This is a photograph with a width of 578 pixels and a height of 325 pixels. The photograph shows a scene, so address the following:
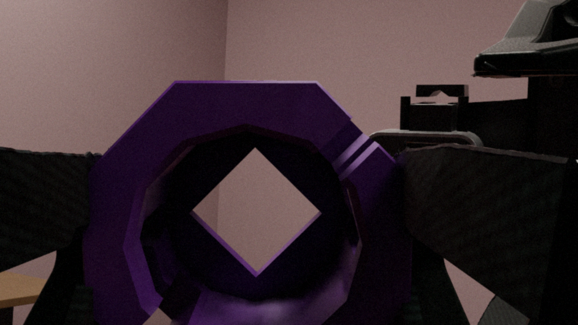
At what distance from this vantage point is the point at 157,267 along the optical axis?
0.286 ft

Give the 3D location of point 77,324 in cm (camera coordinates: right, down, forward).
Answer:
(-2.6, 2.0, 7.4)

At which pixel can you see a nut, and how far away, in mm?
[143,198], 77 mm

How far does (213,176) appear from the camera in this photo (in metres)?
0.10

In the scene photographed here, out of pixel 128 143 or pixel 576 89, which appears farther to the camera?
pixel 576 89

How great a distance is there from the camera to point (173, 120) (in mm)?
75

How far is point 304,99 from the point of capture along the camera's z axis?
0.244 ft

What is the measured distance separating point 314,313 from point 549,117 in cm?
13.3

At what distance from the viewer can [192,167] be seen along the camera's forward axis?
9.6cm

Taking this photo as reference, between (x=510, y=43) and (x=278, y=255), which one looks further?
(x=510, y=43)

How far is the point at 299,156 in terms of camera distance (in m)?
0.10

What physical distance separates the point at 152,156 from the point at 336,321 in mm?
32

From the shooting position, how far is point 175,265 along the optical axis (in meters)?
0.10

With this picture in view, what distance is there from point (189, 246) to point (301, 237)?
0.02 m

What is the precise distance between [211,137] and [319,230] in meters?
0.03

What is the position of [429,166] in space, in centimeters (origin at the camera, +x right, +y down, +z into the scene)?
(1.4, 0.0, 6.2)

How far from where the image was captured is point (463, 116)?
21.7 centimetres

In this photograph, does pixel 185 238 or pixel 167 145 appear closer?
pixel 167 145
